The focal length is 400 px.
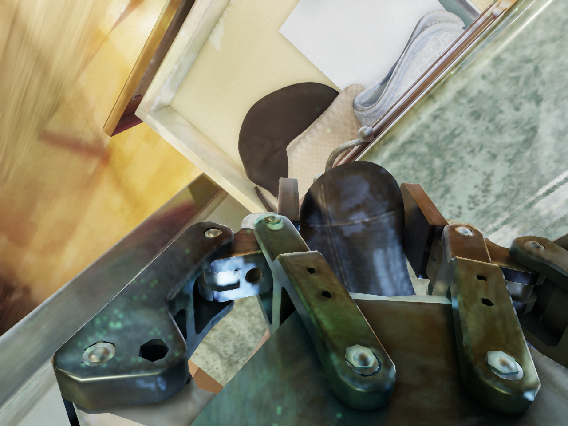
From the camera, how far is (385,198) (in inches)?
5.78

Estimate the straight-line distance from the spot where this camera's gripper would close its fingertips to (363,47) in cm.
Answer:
46.5

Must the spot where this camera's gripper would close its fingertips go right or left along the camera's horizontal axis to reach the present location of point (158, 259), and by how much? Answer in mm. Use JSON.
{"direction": "left", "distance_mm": 57}

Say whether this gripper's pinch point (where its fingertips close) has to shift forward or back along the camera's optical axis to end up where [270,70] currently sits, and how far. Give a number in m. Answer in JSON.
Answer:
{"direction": "forward", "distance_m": 0.459}

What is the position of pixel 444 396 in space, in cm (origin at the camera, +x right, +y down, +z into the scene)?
(2.9, 3.3, 7.2)

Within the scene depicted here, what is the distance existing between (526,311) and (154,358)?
0.108 meters

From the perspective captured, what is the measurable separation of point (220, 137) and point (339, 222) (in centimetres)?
58.1

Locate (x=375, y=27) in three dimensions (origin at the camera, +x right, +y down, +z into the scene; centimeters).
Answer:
(12.5, -25.4, 54.9)

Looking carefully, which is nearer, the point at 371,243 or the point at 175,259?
the point at 175,259

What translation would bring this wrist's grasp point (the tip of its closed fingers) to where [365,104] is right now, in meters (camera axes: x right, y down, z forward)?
(0.092, -0.152, 0.413)

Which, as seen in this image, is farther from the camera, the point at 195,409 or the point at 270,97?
the point at 270,97

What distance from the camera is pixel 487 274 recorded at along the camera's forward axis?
96 millimetres

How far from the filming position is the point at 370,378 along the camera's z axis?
6.8 cm

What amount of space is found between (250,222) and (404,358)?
0.224ft

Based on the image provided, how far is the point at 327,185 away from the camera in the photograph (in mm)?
156

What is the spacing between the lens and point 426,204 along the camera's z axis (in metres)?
0.144

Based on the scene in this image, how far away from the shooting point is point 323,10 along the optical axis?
0.553m

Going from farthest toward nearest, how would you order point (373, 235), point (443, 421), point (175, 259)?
point (373, 235), point (175, 259), point (443, 421)

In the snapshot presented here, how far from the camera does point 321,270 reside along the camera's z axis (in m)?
0.094

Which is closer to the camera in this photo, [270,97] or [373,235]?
[373,235]

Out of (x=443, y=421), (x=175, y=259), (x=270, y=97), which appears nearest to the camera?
(x=443, y=421)

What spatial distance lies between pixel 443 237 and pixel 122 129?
2.135 ft

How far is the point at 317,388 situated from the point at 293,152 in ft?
1.960

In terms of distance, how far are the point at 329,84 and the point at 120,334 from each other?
1.928ft

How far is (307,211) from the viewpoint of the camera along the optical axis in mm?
164

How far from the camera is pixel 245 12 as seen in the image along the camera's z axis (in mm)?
600

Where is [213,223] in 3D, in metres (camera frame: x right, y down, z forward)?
(-0.021, 0.003, 0.119)
